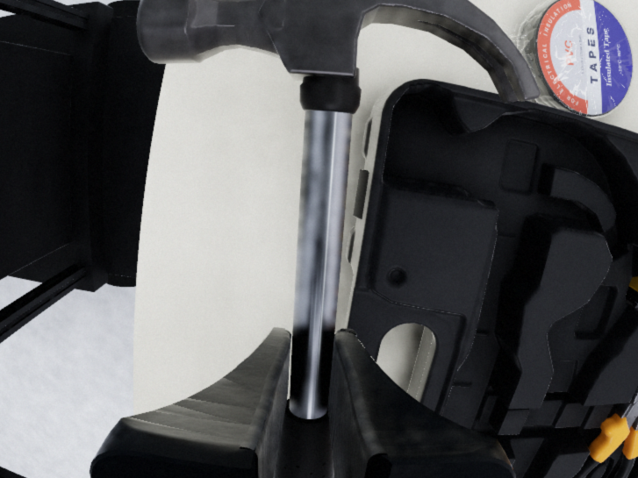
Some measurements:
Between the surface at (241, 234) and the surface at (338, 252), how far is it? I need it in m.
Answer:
around 0.083 meters
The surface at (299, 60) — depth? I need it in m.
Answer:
around 0.087 meters
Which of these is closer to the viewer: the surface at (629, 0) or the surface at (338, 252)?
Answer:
the surface at (338, 252)
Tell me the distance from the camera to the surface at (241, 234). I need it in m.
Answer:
around 0.176 meters
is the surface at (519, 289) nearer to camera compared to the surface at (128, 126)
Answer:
yes
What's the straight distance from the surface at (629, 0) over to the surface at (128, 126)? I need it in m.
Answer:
around 0.763 meters
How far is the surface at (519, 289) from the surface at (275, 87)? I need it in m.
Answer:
around 0.129 meters
